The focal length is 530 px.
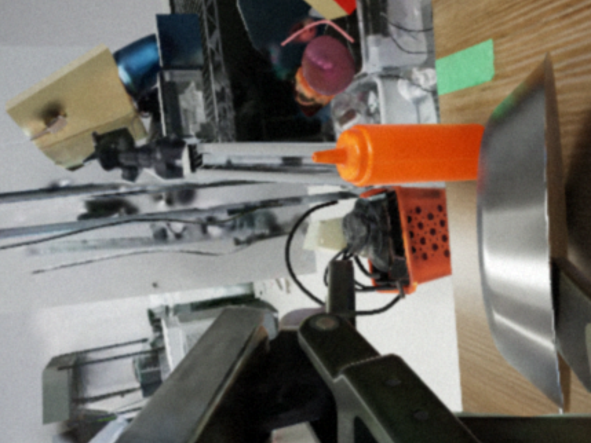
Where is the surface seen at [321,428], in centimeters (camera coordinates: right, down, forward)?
(0.6, 4.7, 12.0)

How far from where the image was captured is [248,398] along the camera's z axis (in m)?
0.11

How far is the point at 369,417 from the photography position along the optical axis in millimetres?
87

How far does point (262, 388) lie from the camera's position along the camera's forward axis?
0.11m

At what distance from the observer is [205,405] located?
8.8 centimetres

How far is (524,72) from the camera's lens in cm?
27.6

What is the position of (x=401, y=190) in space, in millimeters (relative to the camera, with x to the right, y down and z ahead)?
(298, -87, 1471)

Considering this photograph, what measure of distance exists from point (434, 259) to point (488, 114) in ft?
4.09

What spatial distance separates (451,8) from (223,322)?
29.1cm

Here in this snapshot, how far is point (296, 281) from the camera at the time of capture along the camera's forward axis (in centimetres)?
150.5

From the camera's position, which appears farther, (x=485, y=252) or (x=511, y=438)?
(x=485, y=252)

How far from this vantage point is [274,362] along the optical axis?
11.5 cm

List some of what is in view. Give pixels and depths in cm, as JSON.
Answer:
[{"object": "orange sauce bottle", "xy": [382, 153], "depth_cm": 27.9}, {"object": "silver metal pan", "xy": [518, 252], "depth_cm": 15.5}]

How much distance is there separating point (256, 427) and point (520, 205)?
0.320 feet

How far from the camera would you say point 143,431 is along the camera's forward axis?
8.3 centimetres

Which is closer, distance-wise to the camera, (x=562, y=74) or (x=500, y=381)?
(x=562, y=74)

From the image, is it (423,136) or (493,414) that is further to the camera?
(423,136)

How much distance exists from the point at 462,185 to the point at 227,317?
26.3cm
